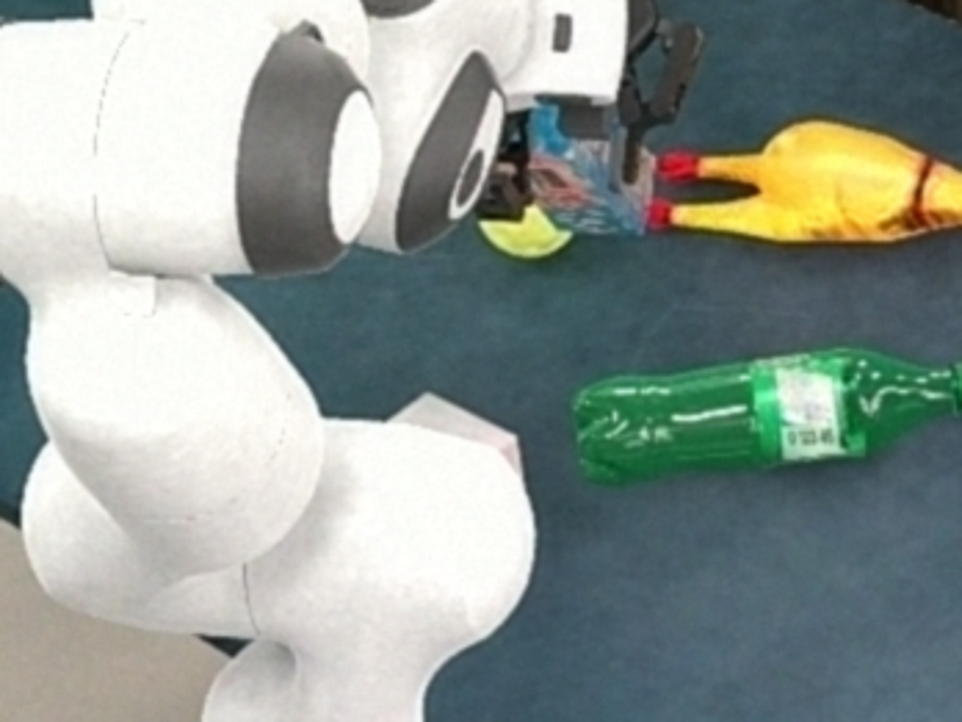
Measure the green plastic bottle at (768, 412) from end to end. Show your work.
Actual size: about 22.9 cm
Edges: (577, 436), (961, 388)
Size in pixels = sqrt((961 - 577)^2 + (436 - 388)^2) = 387 px
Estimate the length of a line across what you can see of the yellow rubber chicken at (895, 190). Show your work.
Actual size: about 6.2 cm
Edges: (892, 240), (900, 141)
Size in pixels = sqrt((900 - 892)^2 + (240 - 141)^2) = 99 px
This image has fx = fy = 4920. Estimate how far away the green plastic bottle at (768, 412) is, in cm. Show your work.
Depth = focal length * actual size / size in pixels = 4920 * 22.9 / 387 = 291.1 cm
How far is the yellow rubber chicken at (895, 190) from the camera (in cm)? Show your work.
Depth = focal length * actual size / size in pixels = 4920 * 6.2 / 99 = 308.1 cm
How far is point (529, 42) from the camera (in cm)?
261.7
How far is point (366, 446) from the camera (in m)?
2.396
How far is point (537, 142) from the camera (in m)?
2.812
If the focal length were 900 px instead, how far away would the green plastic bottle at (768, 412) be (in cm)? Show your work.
Depth = focal length * actual size / size in pixels = 900 * 22.9 / 387 = 53.3 cm
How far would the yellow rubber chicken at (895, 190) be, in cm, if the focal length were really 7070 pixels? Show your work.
Depth = focal length * actual size / size in pixels = 7070 * 6.2 / 99 = 442.8 cm
